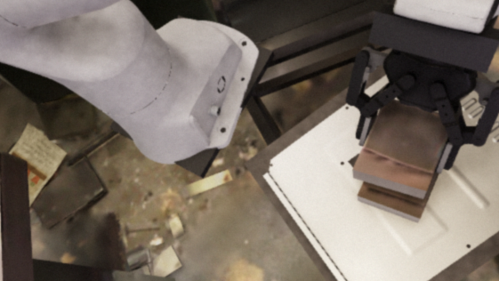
the dark rectangular plate at (76,186) range from camera = 1.41 m
length of the dark rectangular plate at (76,186) = 0.22 m
